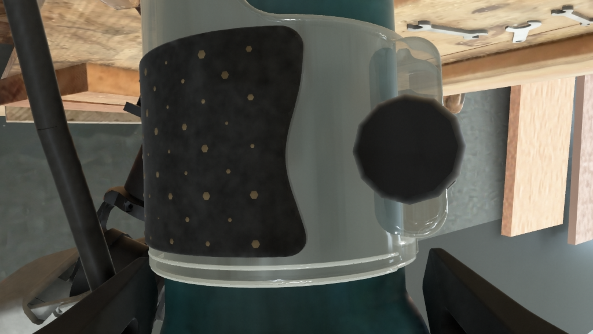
In this image, the depth of the flat silver spanner seen at (518, 32) is roughly 23.8 inches.
In the real scene, the flat silver spanner seen at (518, 32) and the large silver wrench seen at (459, 32) are separated by 3.7 inches, point to point.
The vector from pixel (120, 159) to the small silver wrench seen at (567, 11) has a length of 54.2 inches.
The distance from the camera to the large silver wrench seen at (459, 32) is 22.8 inches.
